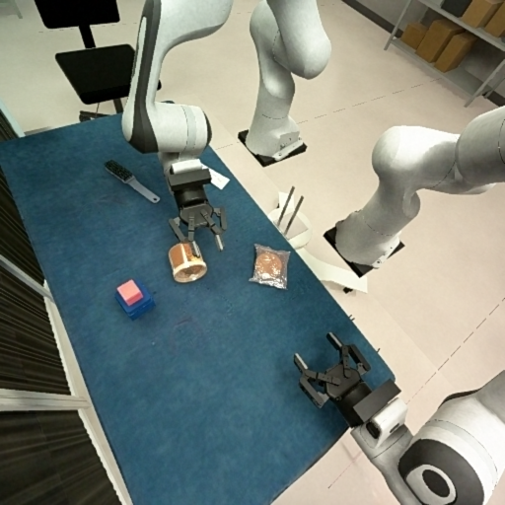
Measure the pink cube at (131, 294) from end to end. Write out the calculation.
Actual span ≈ 4.5 cm
Endpoints: (124, 284), (136, 301)
Apparent span = √((136 - 124)² + (301 - 284)²) = 21 px
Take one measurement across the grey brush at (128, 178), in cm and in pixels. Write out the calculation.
Actual span ≈ 21.2 cm
Endpoints: (105, 162), (159, 200)
Apparent span = √((159 - 105)² + (200 - 162)²) = 66 px
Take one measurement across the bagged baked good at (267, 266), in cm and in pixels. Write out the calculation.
Actual span ≈ 9.2 cm
Endpoints: (254, 264), (286, 269)
Apparent span = √((286 - 254)² + (269 - 264)²) = 32 px
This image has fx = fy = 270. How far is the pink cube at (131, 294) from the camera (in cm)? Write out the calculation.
Depth = focal length × actual span / apparent span = 270 × 4.5 / 21 = 57.9 cm
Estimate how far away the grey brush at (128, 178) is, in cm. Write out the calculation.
Depth = focal length × actual span / apparent span = 270 × 21.2 / 66 = 86.7 cm
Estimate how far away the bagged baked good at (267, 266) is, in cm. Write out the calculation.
Depth = focal length × actual span / apparent span = 270 × 9.2 / 32 = 77.6 cm
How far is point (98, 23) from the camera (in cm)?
154.7
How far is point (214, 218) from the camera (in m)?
0.831
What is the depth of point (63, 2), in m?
1.404
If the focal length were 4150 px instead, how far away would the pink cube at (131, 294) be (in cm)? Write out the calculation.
Depth = focal length × actual span / apparent span = 4150 × 4.5 / 21 = 889.3 cm
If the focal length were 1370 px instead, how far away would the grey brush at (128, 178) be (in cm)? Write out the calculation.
Depth = focal length × actual span / apparent span = 1370 × 21.2 / 66 = 440.1 cm
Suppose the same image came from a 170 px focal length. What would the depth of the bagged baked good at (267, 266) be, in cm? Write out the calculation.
Depth = focal length × actual span / apparent span = 170 × 9.2 / 32 = 48.9 cm
